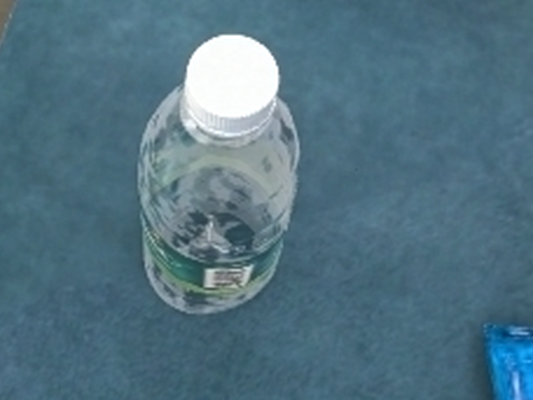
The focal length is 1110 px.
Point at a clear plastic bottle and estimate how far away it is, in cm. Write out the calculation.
Pixel: (197, 211)
Endpoints: (138, 192), (292, 208)
Span in the image = √((292 − 138)² + (208 − 192)²) = 155 px
Actual span ≈ 6.1 cm
Depth = focal length × actual span ÷ span in the image = 1110 × 6.1 ÷ 155 = 43.7 cm
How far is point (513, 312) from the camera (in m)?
0.577
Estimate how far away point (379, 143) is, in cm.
60.5
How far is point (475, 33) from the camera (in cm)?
64.2
